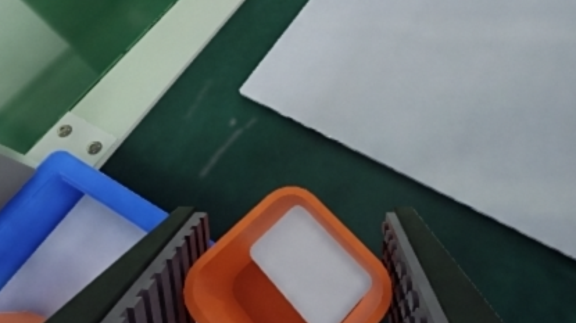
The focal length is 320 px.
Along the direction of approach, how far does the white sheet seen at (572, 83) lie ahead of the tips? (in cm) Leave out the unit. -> 13.7
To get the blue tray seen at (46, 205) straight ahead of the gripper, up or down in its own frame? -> down
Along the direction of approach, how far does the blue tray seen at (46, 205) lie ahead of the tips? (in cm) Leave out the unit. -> 7.1
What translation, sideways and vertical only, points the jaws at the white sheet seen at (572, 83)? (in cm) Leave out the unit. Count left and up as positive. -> [-16.7, 3.4]
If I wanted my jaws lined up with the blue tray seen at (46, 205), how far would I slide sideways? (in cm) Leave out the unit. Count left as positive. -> 12.6
